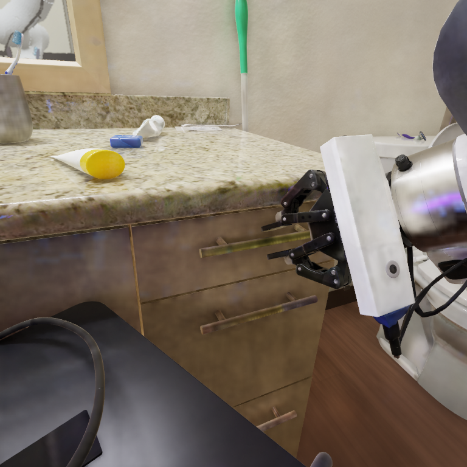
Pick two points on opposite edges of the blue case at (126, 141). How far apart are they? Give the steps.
Physical size: about 5.4 cm
Edge pixels: (110, 141), (142, 141)
Size in pixels = 142 - 110 = 32 px
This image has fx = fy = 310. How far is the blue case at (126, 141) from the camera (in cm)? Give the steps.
Depth = focal length * physical size / size in pixels = 310 * 5.4 / 32 = 52.3 cm
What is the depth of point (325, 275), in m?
0.341
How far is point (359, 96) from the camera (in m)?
1.066
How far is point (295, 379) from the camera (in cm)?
62.7
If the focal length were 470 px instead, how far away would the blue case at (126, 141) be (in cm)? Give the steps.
Depth = focal length * physical size / size in pixels = 470 * 5.4 / 32 = 79.3 cm
